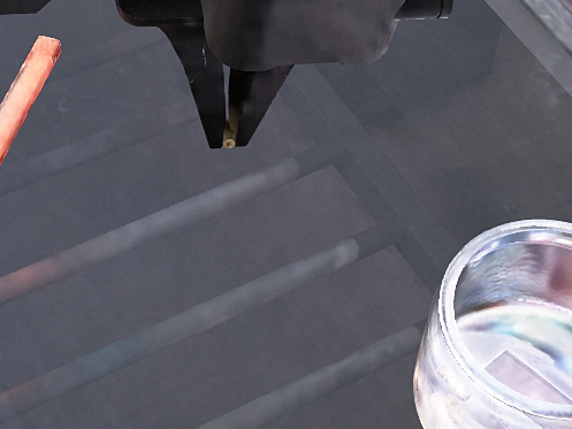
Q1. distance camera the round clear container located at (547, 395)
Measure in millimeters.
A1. approx. 453 millimetres

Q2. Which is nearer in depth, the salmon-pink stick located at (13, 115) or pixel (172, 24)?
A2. pixel (172, 24)

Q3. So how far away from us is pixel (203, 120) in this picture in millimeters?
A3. approx. 440 millimetres

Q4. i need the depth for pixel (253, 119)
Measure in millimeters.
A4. approx. 445 millimetres

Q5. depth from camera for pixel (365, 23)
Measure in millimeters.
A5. approx. 337 millimetres

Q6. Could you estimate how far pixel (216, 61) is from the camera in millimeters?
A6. approx. 420 millimetres

